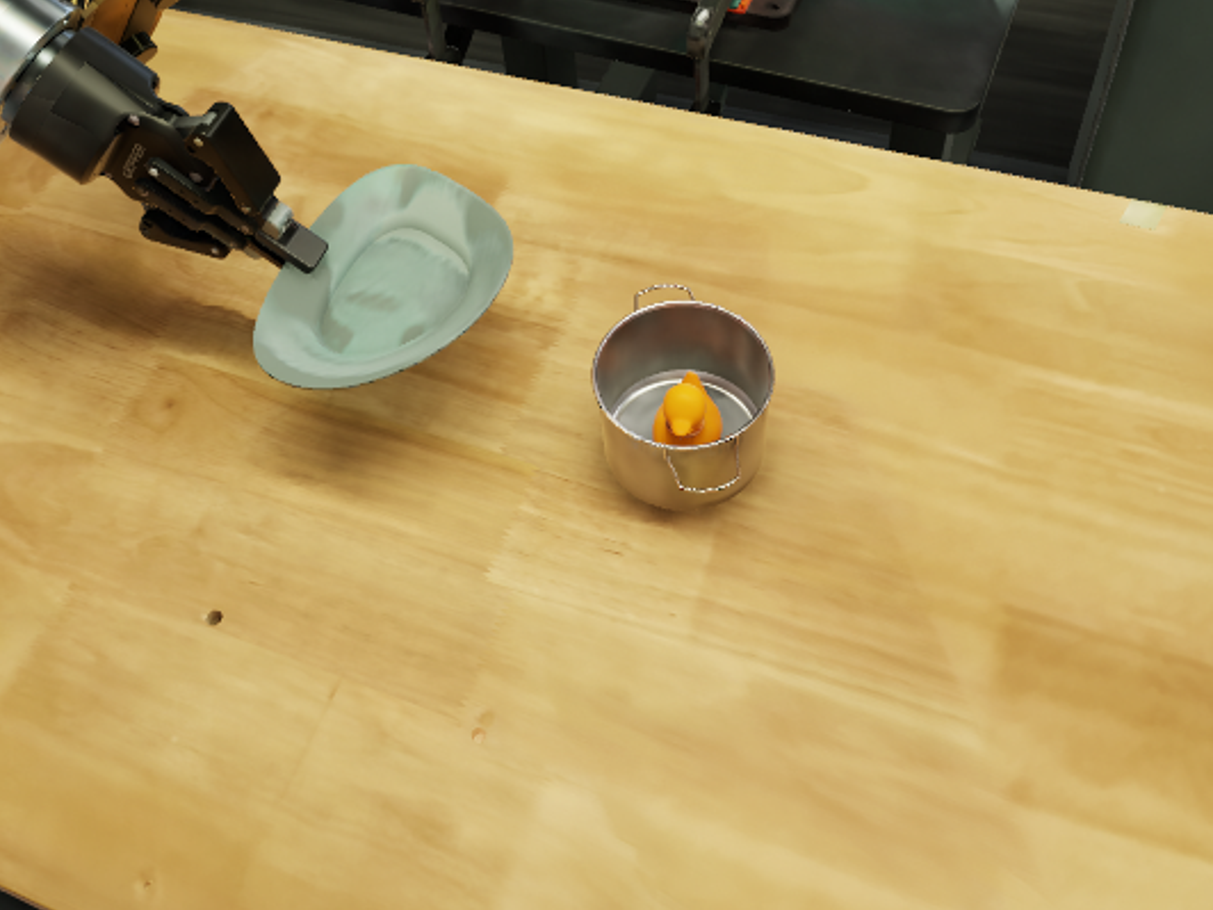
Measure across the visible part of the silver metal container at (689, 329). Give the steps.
Physical size ≈ 11.5 cm
Edges: (664, 508), (693, 298)
Size in pixels = √((693 − 664)² + (508 − 298)²) = 212 px
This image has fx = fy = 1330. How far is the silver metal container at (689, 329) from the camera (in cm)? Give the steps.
Distance from the camera = focal length × physical size ÷ size in pixels = 1330 × 11.5 ÷ 212 = 72.1 cm
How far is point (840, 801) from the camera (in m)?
0.614
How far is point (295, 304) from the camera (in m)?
0.738
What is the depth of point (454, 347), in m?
0.810
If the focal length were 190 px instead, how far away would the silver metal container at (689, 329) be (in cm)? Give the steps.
Distance from the camera = focal length × physical size ÷ size in pixels = 190 × 11.5 ÷ 212 = 10.3 cm
